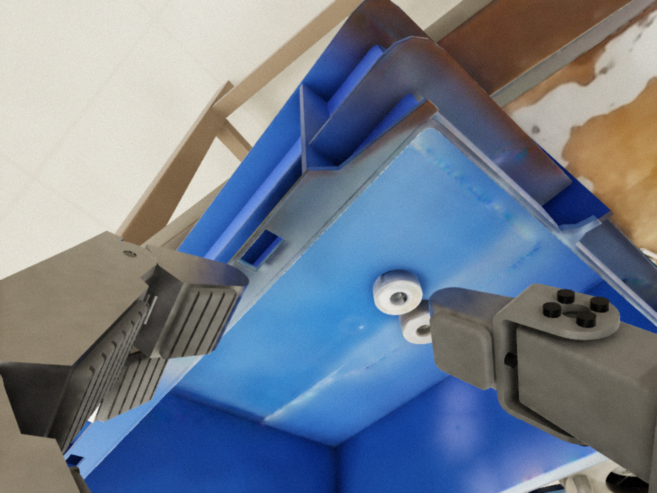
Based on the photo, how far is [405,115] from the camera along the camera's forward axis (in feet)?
0.420

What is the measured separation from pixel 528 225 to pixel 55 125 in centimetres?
120.8

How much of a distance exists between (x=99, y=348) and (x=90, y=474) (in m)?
0.336

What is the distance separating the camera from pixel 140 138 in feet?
3.632

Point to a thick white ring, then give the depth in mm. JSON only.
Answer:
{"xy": [396, 302], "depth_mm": 324}

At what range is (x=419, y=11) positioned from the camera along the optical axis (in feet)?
3.037

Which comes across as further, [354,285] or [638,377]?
[354,285]

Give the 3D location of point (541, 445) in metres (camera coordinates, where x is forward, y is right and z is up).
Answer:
(0.309, 0.160, -0.150)

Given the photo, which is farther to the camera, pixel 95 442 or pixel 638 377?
pixel 95 442

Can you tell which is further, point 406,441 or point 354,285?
point 406,441

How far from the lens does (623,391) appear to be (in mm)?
81

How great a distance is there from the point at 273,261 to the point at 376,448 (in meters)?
0.356

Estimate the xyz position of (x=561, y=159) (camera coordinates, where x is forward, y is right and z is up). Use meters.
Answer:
(0.273, 0.154, 0.058)

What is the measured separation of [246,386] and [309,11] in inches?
33.31

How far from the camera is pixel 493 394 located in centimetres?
36.1

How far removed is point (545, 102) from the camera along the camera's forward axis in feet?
0.809

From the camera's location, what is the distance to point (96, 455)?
253 millimetres

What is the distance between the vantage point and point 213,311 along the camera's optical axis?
0.349 ft
